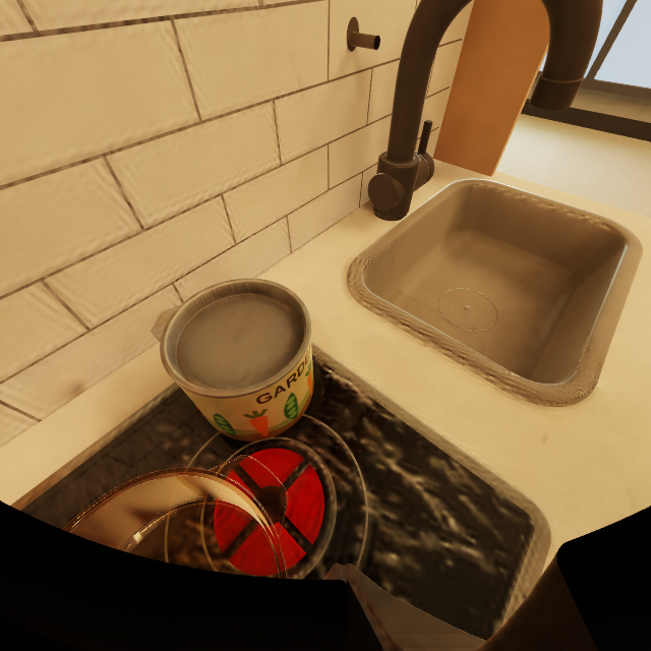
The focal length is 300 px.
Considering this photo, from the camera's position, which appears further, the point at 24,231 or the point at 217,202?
the point at 217,202

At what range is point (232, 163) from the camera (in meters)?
0.18

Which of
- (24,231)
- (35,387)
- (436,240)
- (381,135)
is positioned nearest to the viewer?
(24,231)

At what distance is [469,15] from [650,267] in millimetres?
278

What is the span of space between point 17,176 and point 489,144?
39.6cm

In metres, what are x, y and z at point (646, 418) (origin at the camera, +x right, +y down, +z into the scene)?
(0.181, 0.053, 0.169)

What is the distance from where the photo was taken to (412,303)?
0.32 meters

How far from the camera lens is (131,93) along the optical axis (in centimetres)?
12.5

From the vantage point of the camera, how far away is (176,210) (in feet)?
0.54

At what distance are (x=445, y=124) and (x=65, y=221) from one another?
0.38 metres

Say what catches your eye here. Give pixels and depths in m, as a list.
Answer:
- tap lever (425, 133): 0.273 m

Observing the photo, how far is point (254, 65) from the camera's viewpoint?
6.18 inches

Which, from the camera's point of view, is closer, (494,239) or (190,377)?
(190,377)

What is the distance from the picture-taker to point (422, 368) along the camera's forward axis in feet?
0.62

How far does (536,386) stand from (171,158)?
23.5 cm

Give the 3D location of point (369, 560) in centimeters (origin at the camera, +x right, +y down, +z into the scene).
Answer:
(1.9, 9.9, 12.6)

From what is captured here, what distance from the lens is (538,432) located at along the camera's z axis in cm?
16.4

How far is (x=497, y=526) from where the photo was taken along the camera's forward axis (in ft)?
0.44
